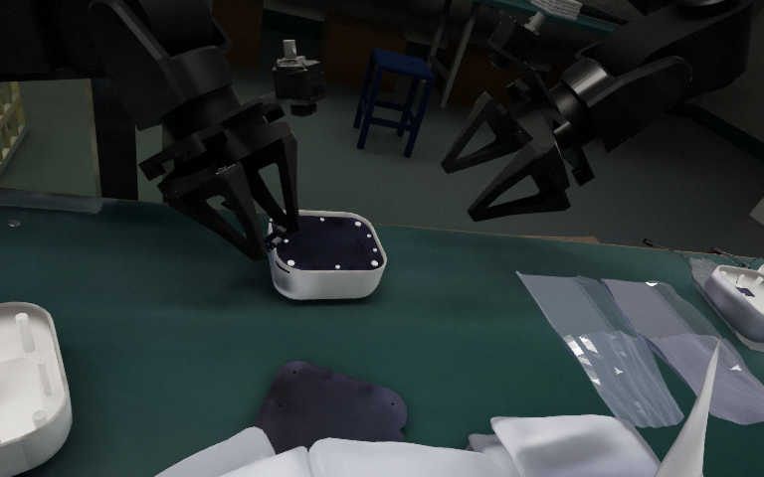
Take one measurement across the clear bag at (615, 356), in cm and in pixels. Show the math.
True size ≈ 19.2 cm
Opposite edges: (558, 277), (666, 426)
Size in the image = √((666 − 558)² + (426 − 277)²) = 184 px
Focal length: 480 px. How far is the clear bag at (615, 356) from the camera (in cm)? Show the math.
Depth = focal length × true size ÷ size in the image = 480 × 19.2 ÷ 184 = 50.1 cm
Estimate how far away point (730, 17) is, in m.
0.354
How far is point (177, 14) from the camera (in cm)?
32.1
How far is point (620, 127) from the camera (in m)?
0.385
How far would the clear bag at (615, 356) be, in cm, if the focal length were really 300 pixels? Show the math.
Depth = focal length × true size ÷ size in the image = 300 × 19.2 ÷ 184 = 31.3 cm
